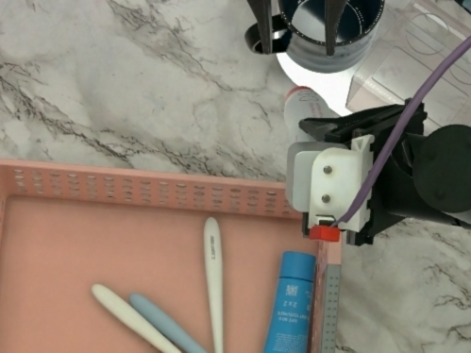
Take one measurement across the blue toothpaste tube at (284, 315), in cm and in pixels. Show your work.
Actual size: about 3.1 cm
Endpoints: (271, 314), (309, 318)
Apparent size = sqrt((309 - 271)^2 + (318 - 314)^2) = 38 px
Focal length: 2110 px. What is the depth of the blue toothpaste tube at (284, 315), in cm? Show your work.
Depth = focal length * actual size / apparent size = 2110 * 3.1 / 38 = 172.1 cm
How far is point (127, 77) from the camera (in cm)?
182.7
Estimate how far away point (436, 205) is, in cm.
133.0
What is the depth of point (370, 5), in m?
1.816
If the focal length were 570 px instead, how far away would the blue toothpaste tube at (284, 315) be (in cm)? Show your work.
Depth = focal length * actual size / apparent size = 570 * 3.1 / 38 = 46.5 cm
